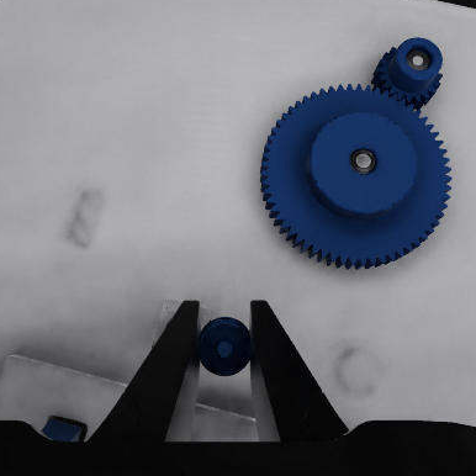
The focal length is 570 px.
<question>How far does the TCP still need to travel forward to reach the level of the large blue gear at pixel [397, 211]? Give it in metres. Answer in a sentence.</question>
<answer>Only counting the approach direction, the large blue gear at pixel [397, 211] is forward of the fingertip plane by 0.046 metres.</answer>
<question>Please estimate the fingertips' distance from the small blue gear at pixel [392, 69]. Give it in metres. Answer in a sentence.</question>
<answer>The gap from the gripper tips to the small blue gear at pixel [392, 69] is around 0.103 metres.</answer>
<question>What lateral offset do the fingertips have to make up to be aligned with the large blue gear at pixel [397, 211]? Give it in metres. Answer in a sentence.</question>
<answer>Laterally, the large blue gear at pixel [397, 211] lies away from the gripper tips by 0.056 metres right.</answer>
